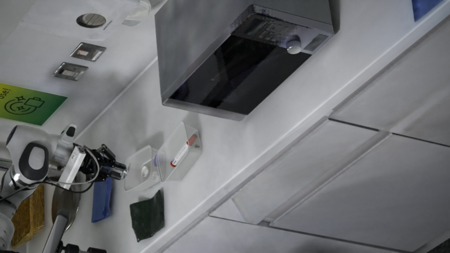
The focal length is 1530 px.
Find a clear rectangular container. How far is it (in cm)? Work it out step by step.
Location: (165, 174)
Endpoints: (159, 178), (196, 129)
Size in the image = √((196 − 159)² + (178 − 129)²) = 61 px
Real size ≈ 18.1 cm
Depth = focal length × real size ÷ size in the image = 1530 × 18.1 ÷ 61 = 454.0 cm
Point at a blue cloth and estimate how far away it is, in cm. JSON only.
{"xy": [99, 212], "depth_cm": 474.1}
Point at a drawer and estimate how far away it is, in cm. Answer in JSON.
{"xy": [248, 202], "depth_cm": 423.0}
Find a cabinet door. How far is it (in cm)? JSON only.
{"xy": [387, 204], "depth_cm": 431.1}
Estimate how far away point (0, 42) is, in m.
3.952
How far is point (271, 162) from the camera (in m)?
4.061
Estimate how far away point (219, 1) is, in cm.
378.7
